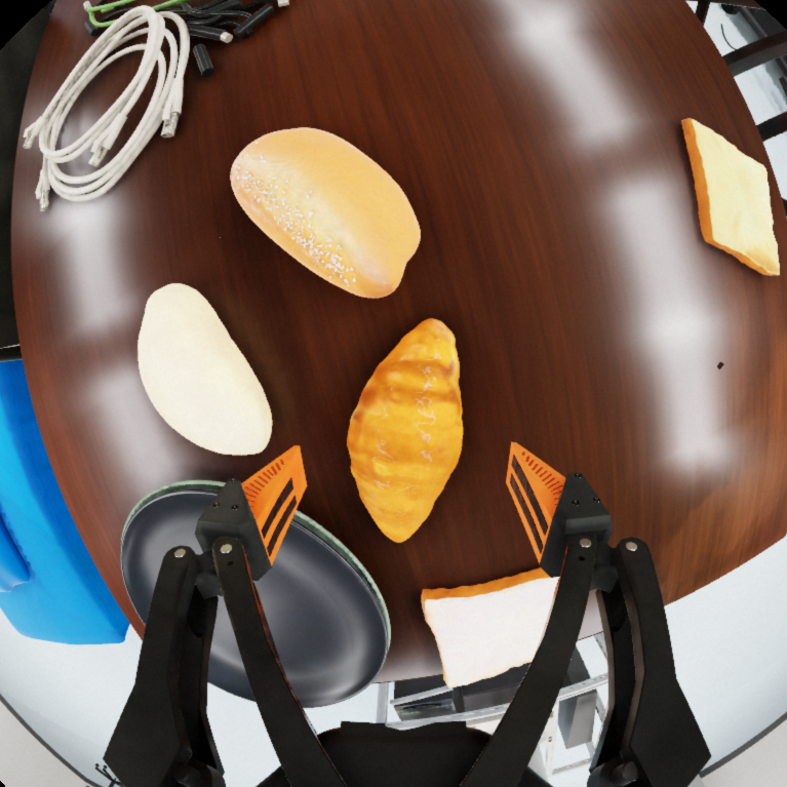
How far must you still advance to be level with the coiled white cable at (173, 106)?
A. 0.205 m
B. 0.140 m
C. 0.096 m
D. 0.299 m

C.

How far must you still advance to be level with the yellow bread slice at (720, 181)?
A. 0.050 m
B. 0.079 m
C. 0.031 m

B.

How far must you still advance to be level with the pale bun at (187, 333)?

0.016 m

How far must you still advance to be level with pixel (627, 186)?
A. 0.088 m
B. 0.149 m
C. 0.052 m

A.

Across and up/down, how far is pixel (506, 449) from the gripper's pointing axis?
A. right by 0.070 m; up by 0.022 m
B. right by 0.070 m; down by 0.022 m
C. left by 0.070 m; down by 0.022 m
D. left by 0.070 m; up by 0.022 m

B.

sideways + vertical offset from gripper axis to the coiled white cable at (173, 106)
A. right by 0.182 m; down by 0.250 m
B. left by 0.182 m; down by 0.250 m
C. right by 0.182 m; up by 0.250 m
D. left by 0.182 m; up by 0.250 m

D.

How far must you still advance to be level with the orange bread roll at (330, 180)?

0.016 m

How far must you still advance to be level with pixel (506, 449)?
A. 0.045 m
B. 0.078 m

A.

